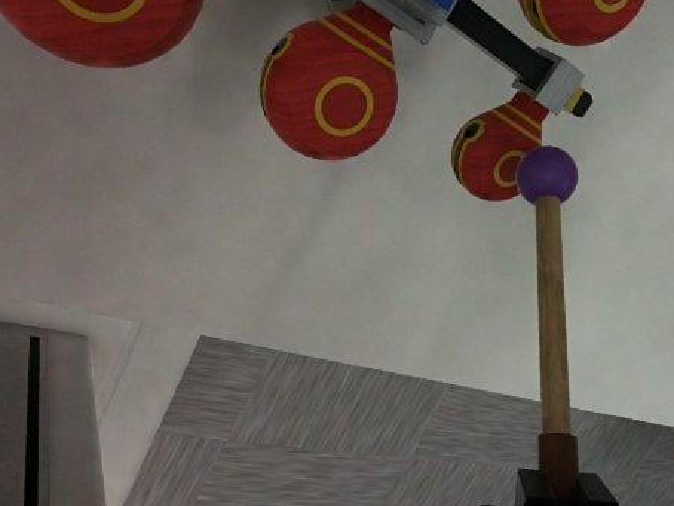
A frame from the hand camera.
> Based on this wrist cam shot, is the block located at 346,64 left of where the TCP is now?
Yes
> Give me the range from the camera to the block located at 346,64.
19.8 cm
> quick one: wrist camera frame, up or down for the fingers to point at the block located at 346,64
Up
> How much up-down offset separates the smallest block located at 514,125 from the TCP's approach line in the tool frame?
Up: 11.4 cm
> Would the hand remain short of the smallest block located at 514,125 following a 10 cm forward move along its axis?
No
